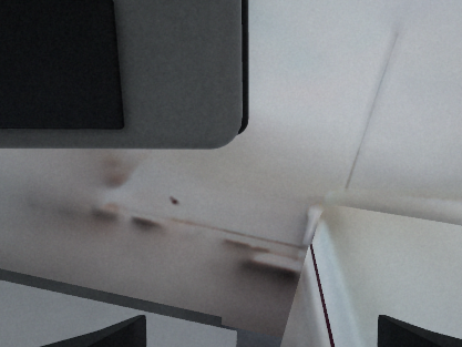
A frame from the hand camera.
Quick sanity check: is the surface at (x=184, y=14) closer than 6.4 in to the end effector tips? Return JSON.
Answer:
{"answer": false}
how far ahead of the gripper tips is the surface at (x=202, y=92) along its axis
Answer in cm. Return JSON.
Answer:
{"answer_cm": 35}
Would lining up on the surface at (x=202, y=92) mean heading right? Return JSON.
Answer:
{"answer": false}
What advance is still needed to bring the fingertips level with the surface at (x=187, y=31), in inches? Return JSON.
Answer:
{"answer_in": 13}
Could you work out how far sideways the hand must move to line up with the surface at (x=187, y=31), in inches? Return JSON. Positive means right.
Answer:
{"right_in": -3}
